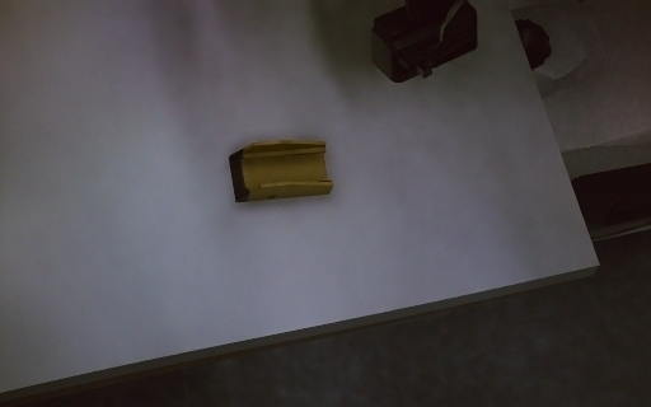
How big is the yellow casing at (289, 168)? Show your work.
Real size ~ 6.3 cm
Edges: (231, 173), (325, 165)
Size in the image = sqrt((325 - 231)**2 + (173 - 165)**2) = 94 px
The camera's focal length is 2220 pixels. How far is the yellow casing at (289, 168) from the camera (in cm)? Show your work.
Distance = focal length * real size / size in the image = 2220 * 6.3 / 94 = 148.8 cm
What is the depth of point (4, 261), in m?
1.411
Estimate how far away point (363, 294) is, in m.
1.444
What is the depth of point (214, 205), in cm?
145.0
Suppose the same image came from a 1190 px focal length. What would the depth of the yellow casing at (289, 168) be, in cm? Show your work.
Distance = focal length * real size / size in the image = 1190 * 6.3 / 94 = 79.8 cm
